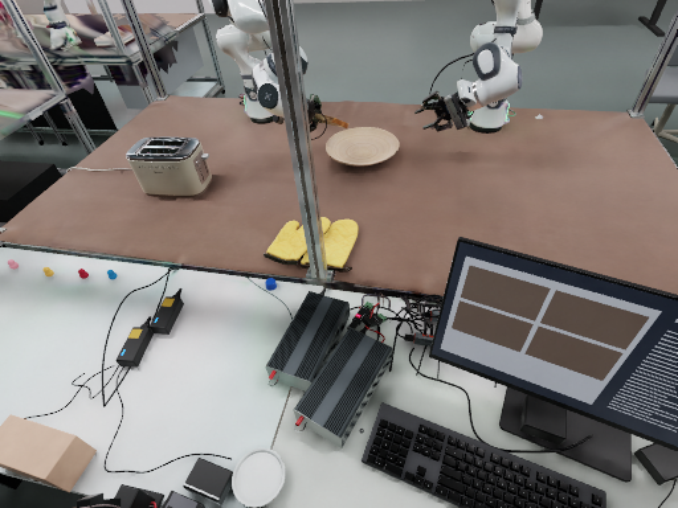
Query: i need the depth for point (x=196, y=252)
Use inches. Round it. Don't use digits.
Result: fifty-one inches
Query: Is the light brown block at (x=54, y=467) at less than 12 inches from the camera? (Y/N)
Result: N
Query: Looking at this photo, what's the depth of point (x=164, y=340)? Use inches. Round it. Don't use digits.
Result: forty-two inches
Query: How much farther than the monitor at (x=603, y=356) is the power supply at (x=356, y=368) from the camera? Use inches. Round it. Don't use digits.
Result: nine inches
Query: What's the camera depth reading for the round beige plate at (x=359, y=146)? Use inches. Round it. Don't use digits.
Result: sixty-five inches
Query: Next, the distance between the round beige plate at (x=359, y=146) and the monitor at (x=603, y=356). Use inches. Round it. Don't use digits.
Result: forty-nine inches
